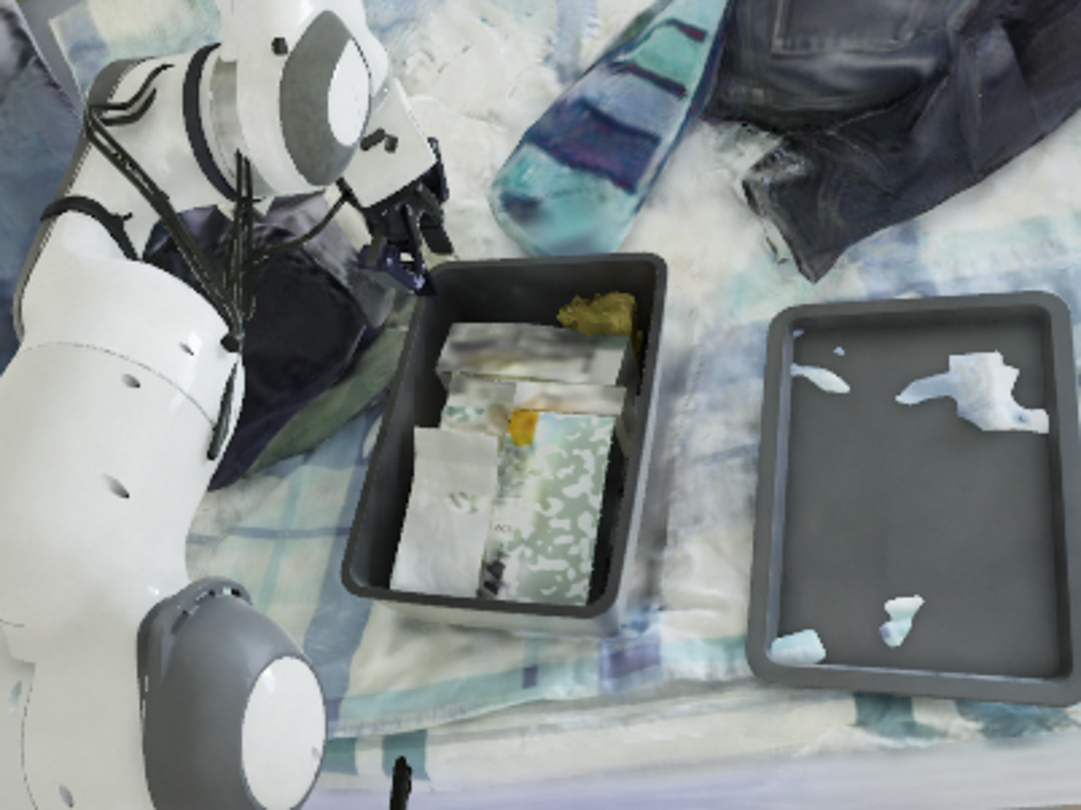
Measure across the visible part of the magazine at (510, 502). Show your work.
Real size ≈ 14.0 cm
Opposite edges: (449, 494), (599, 515)
Apparent size = √((599 - 449)² + (515 - 494)²) = 151 px
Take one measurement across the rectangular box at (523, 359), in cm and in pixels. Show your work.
Real size ≈ 19.0 cm
Opposite edges: (441, 354), (637, 368)
Apparent size = √((637 - 441)² + (368 - 354)²) = 196 px
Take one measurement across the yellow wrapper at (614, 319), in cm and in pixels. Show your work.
Real size ≈ 7.8 cm
Opposite edges: (575, 298), (642, 335)
Apparent size = √((642 - 575)² + (335 - 298)²) = 77 px
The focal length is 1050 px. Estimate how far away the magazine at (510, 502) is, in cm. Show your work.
Distance from the camera = focal length · real size / apparent size = 1050 · 14.0 / 151 = 97.4 cm
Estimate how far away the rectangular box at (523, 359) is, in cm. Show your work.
Distance from the camera = focal length · real size / apparent size = 1050 · 19.0 / 196 = 101.8 cm
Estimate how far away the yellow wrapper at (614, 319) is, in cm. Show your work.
Distance from the camera = focal length · real size / apparent size = 1050 · 7.8 / 77 = 106.4 cm
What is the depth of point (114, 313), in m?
0.496
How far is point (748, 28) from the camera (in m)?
1.073
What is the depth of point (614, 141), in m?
1.146
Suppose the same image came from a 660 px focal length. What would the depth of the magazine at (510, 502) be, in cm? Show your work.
Distance from the camera = focal length · real size / apparent size = 660 · 14.0 / 151 = 61.2 cm
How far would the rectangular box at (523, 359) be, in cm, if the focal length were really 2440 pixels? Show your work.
Distance from the camera = focal length · real size / apparent size = 2440 · 19.0 / 196 = 236.5 cm
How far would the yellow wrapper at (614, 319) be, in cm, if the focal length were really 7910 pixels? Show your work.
Distance from the camera = focal length · real size / apparent size = 7910 · 7.8 / 77 = 801.3 cm
